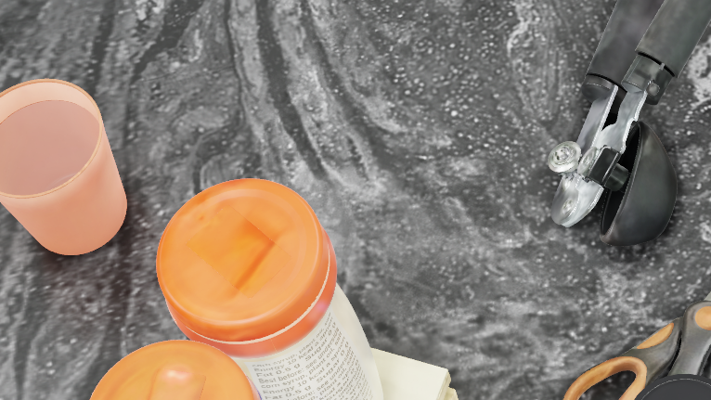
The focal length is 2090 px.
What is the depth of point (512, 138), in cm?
117.2
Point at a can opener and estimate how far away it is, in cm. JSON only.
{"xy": [622, 76], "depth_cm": 115.8}
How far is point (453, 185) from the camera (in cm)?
116.3
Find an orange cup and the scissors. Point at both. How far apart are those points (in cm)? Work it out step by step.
Orange cup: pixel (49, 199), depth ≈ 110.0 cm
Scissors: pixel (696, 329), depth ≈ 109.1 cm
Difference in the image plane ≈ 34.7 cm
Depth difference = 110.0 − 109.1 = 0.9 cm
Total distance = √(difference in the image plane² + depth difference²) = √(34.7² + 0.9²) = 34.7 cm
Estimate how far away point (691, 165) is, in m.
1.150
